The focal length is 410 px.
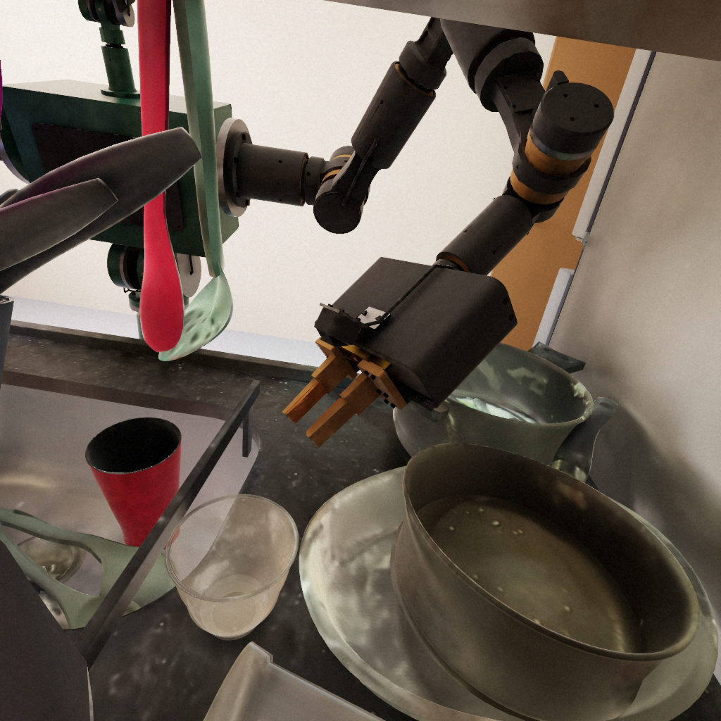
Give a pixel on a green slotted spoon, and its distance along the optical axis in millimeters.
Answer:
(191,20), 206 millimeters

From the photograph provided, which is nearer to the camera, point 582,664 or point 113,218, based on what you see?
point 113,218

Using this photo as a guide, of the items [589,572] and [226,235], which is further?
[226,235]

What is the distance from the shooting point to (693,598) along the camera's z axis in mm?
239

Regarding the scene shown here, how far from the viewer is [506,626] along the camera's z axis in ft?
0.668

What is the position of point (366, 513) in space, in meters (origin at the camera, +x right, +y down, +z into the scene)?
(0.005, 0.128, 0.347)

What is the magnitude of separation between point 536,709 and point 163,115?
365mm

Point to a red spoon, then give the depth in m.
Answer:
[162,329], 0.271 m

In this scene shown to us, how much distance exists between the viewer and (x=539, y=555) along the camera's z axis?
31.5 cm

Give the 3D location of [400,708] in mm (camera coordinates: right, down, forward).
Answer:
(22, 188, 224)

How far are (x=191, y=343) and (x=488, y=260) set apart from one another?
0.238 m

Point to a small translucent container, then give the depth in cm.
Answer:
[241,568], 30.3 cm

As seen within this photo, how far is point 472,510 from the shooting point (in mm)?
348

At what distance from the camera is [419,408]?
1.141ft

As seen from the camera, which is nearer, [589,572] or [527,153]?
[589,572]

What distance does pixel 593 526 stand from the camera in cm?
32.8

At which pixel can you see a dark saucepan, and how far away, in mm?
[541, 574], 300 mm

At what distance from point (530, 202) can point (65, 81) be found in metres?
0.889

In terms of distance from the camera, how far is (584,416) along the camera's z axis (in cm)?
38.9

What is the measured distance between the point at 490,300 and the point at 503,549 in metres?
0.190

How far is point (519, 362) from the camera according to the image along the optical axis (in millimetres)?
534
